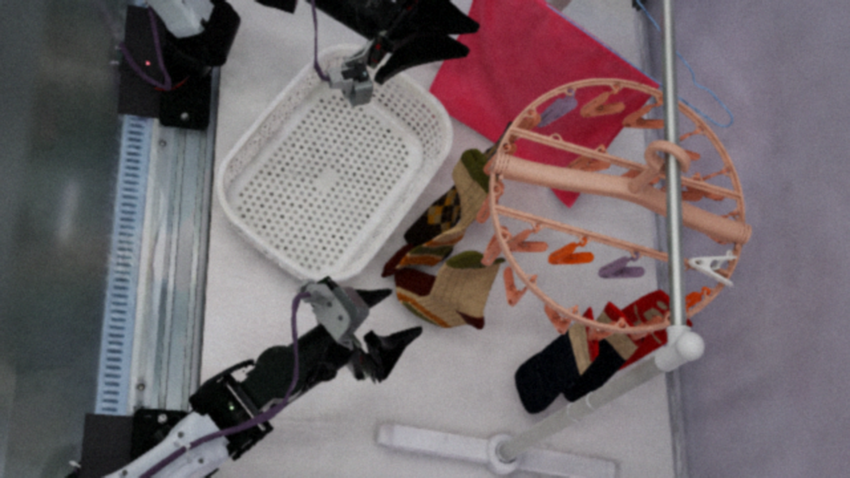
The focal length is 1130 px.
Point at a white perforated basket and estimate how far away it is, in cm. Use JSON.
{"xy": [416, 165], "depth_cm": 171.9}
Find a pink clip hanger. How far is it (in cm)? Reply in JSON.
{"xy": [527, 171], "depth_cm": 135.4}
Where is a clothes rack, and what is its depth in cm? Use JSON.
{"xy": [496, 454], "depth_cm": 157.9}
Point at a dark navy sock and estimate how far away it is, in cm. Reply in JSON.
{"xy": [571, 352], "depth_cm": 146.3}
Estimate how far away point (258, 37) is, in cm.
171.6
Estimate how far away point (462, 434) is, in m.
1.60
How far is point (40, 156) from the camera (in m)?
1.53
